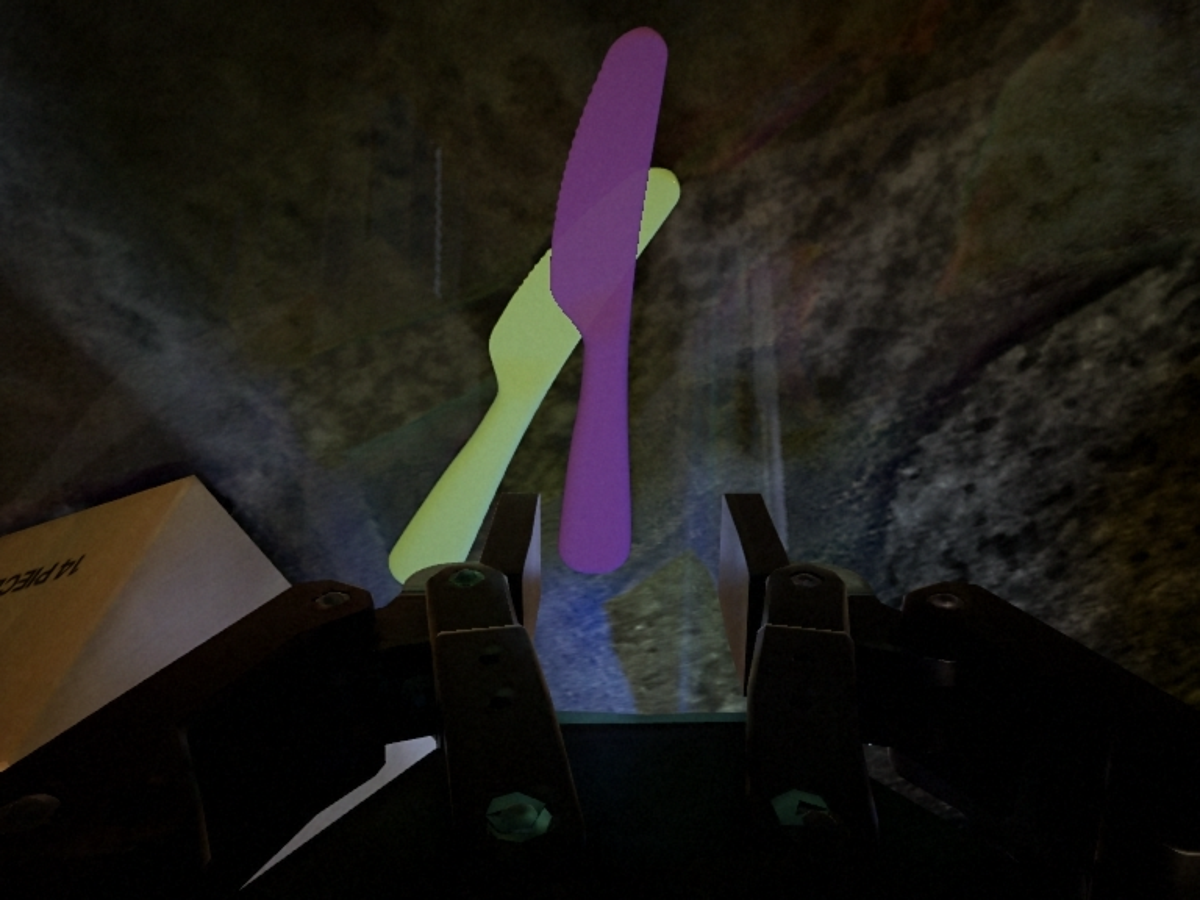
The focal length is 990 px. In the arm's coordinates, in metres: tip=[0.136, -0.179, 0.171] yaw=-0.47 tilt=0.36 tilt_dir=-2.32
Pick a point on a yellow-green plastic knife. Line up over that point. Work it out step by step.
Yellow-green plastic knife: pixel (532, 361)
Going straight down, the gripper lands at: (657, 286)
Offset right in the picture ≈ -0.035 m
Offset up in the picture ≈ -0.024 m
Picture right, in the arm's axes = (cos(yaw), sin(yaw)) = (cos(-0.47), sin(-0.47)) = (0.892, -0.453)
Picture up, in the arm's axes = (-sin(yaw), cos(yaw)) = (0.453, 0.892)
Move = offset right × picture right + offset up × picture up = -0.035 × (0.892, -0.453) + (-0.024) × (0.453, 0.892) = (-0.042, -0.006) m
Goal = tip + move = (0.136, -0.179) + (-0.042, -0.006) = (0.094, -0.185) m
Distance to move = √((-0.042)² + (-0.006)²) = 0.042 m
Already lined up (within 0.02 m)? 0.042 ≥ 0.02, so no
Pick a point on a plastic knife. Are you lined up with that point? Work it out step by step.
Plastic knife: pixel (591, 491)
Going straight down, the gripper lands at: (657, 286)
Offset right in the picture ≈ -0.017 m
Offset up in the picture ≈ -0.067 m
Picture right, in the arm's axes = (cos(yaw), sin(yaw)) = (cos(-0.47), sin(-0.47)) = (0.892, -0.453)
Picture up, in the arm's axes = (-sin(yaw), cos(yaw)) = (0.453, 0.892)
Move = offset right × picture right + offset up × picture up = -0.017 × (0.892, -0.453) + (-0.067) × (0.453, 0.892) = (-0.046, -0.052) m
Goal = tip + move = (0.136, -0.179) + (-0.046, -0.052) = (0.090, -0.231) m
Distance to move = √((-0.046)² + (-0.052)²) = 0.069 m
Lined up (within 0.02 m)? 0.069 ≥ 0.02, so no
